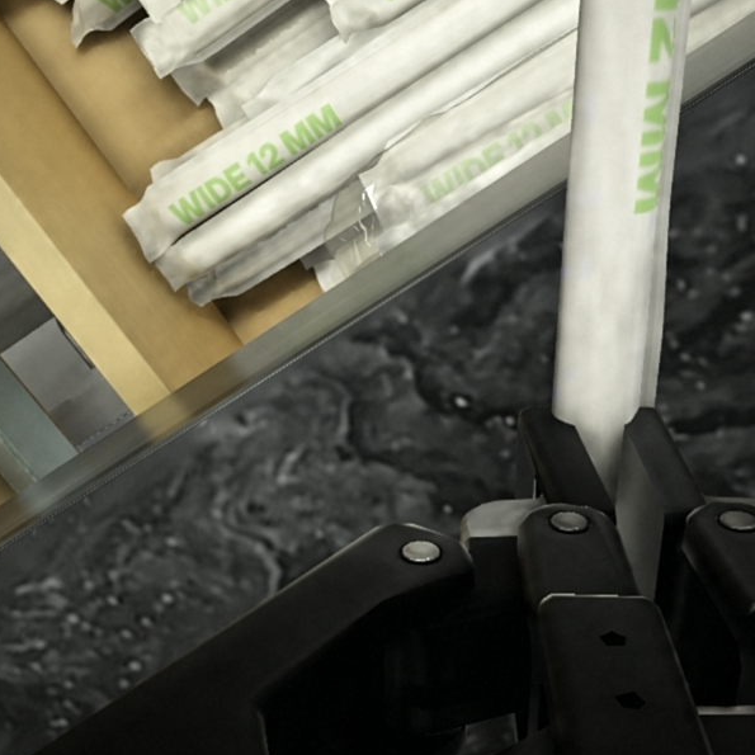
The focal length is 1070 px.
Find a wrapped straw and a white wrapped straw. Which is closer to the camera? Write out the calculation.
Wrapped straw: pixel (424, 38), depth ≈ 29.5 cm
White wrapped straw: pixel (624, 189), depth ≈ 14.3 cm
Compare the depths: 14.3 < 29.5
Closer to the camera: white wrapped straw
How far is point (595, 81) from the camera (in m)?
0.139
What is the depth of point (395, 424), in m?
0.215
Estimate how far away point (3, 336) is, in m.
1.111
